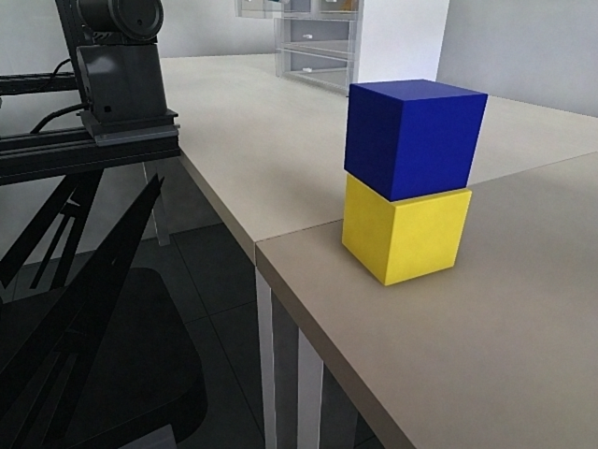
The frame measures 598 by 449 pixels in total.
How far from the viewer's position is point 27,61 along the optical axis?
1.270m

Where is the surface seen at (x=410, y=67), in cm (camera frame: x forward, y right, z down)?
(84.5, 24.7, -34.6)

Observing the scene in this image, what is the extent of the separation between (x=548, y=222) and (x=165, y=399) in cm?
77.8

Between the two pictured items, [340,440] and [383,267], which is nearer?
[383,267]

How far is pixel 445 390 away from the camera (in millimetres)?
187

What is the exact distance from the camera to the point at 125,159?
1.573 ft

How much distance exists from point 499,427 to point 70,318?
0.662 meters

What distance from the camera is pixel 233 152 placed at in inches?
19.47

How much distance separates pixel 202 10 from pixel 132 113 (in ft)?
3.837

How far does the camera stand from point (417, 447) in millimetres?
163

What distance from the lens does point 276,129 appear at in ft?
1.945

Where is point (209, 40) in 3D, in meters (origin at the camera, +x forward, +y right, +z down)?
(1.487, -0.347, -0.714)

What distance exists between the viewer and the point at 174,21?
140.4 centimetres

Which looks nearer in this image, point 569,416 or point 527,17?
point 569,416

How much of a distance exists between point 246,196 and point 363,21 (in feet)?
1.784

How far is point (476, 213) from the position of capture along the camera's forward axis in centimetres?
35.1

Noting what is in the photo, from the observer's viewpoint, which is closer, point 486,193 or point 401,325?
point 401,325
